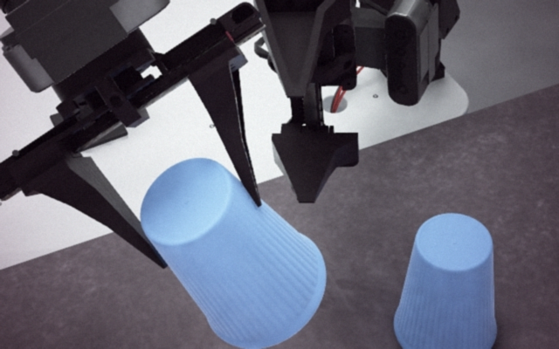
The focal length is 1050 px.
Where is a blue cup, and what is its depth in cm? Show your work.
Pixel: (448, 308)
Endpoints: (404, 280), (493, 280)
Size in the image = 493 - 404 = 89 px
Real size ≈ 6.5 cm
Depth = focal length × real size / size in the image = 1050 × 6.5 / 89 = 76.7 cm
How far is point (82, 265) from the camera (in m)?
0.89
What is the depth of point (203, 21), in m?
1.12
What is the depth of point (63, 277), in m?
0.88
